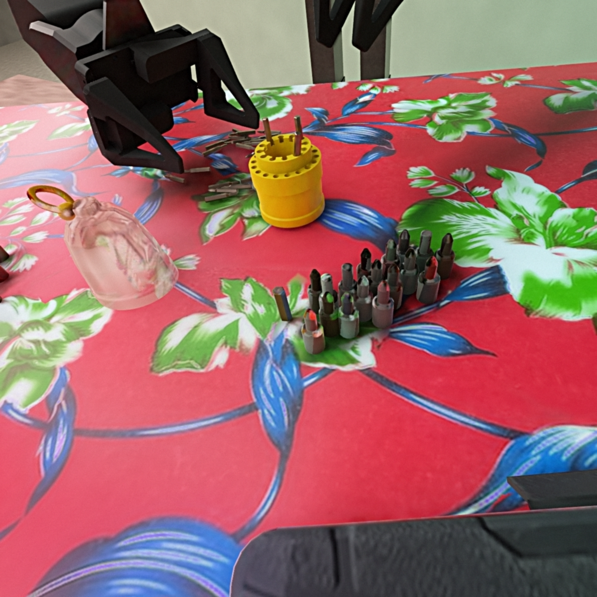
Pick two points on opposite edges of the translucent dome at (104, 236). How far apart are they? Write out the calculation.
Real size ≈ 4.3 cm
Edge pixels: (72, 258), (134, 216)
Size in the image = √((134 − 72)² + (258 − 216)²) = 75 px
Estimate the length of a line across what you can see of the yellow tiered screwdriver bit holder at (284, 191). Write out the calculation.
Real size ≈ 6.6 cm
Edge pixels: (279, 134), (298, 226)
Size in the image = √((298 − 279)² + (226 − 134)²) = 94 px
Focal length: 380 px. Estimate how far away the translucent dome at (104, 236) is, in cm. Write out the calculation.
Depth = focal length × real size / size in the image = 380 × 4.3 / 75 = 21.8 cm
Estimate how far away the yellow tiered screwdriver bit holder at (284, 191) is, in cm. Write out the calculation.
Depth = focal length × real size / size in the image = 380 × 6.6 / 94 = 26.7 cm
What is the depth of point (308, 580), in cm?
10.3
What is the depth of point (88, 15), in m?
0.308
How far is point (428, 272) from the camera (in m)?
0.205
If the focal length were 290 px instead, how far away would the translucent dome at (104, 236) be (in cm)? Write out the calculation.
Depth = focal length × real size / size in the image = 290 × 4.3 / 75 = 16.6 cm
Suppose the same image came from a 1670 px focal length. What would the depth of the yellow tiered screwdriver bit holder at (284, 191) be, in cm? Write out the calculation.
Depth = focal length × real size / size in the image = 1670 × 6.6 / 94 = 117.3 cm
